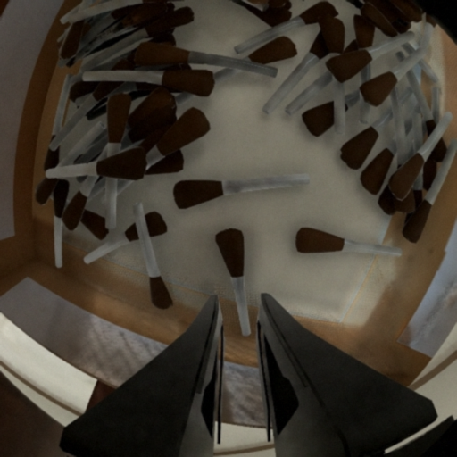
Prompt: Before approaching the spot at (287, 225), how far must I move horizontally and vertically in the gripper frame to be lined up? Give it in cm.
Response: 2.2 centimetres right, 3.3 centimetres up

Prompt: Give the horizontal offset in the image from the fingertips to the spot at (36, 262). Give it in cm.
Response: 13.8 centimetres left

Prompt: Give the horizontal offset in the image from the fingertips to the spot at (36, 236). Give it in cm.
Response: 13.6 centimetres left

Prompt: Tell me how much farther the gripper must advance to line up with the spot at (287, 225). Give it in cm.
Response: ~1.5 centimetres

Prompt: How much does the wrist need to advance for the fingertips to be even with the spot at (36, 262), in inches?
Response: ~1.0 inches

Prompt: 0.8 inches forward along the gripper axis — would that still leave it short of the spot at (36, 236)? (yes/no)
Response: yes

